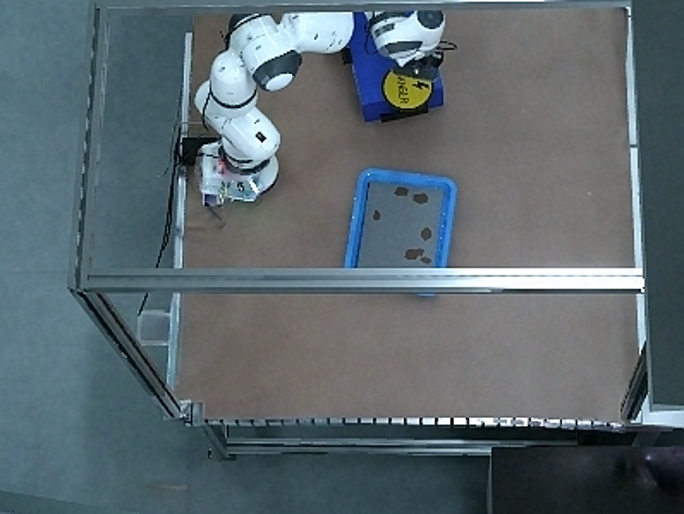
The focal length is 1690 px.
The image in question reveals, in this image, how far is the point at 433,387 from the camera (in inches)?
171.80

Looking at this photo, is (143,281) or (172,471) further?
(172,471)

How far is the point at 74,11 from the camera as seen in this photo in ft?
18.349

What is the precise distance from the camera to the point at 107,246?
5.332 meters

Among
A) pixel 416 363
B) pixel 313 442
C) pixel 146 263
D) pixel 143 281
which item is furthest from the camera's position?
pixel 146 263

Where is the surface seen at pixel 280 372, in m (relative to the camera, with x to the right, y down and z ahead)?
(-0.159, 0.300, 4.402)

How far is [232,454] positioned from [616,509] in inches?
49.11

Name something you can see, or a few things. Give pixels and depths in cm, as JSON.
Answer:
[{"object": "blue tray", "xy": [447, 214], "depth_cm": 447.5}]

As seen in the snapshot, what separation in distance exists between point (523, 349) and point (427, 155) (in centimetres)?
59.7

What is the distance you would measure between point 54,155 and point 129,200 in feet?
0.977

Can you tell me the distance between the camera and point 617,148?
4.528 meters

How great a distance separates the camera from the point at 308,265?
4487mm

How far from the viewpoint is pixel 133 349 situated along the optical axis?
12.273 feet

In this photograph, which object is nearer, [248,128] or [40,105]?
[248,128]

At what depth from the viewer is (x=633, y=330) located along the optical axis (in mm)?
4369

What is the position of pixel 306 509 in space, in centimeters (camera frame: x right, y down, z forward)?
(-10.5, 75.2, 503.8)

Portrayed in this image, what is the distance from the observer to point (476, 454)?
4.900 m

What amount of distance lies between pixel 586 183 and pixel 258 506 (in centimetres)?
141.4
